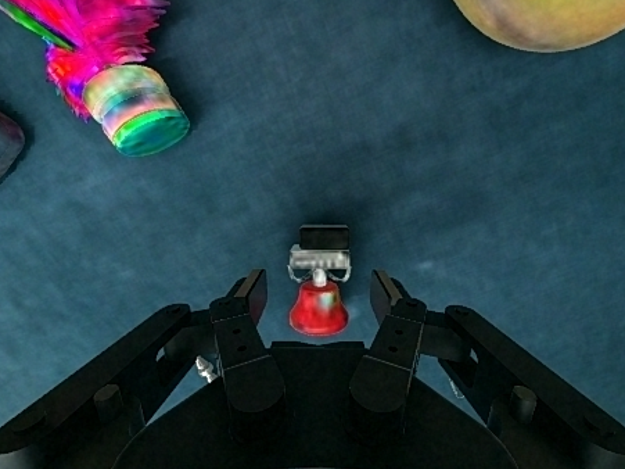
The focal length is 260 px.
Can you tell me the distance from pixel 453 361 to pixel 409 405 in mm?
52

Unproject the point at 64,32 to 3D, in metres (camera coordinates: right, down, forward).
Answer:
(-0.111, -0.091, 0.125)

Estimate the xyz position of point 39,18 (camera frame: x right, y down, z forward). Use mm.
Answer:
(-119, -94, 123)

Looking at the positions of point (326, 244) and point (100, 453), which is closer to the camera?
point (100, 453)

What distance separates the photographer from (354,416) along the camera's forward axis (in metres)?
0.054

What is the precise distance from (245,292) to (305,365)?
55 millimetres

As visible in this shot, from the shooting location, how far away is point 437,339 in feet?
0.326

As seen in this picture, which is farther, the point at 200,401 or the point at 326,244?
the point at 326,244

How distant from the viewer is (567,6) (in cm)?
9.5

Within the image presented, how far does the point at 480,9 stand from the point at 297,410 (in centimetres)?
16.8

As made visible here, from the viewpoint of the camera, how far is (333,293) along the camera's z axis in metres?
0.159

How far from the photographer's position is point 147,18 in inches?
5.14

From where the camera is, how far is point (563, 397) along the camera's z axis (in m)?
0.060

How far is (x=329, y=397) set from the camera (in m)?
0.063

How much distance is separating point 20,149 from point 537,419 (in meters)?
0.271

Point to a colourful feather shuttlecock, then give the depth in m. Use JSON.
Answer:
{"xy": [136, 114], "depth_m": 0.126}

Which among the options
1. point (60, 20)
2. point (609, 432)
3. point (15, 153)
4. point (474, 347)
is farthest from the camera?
point (15, 153)

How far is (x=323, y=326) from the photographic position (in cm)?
15.2
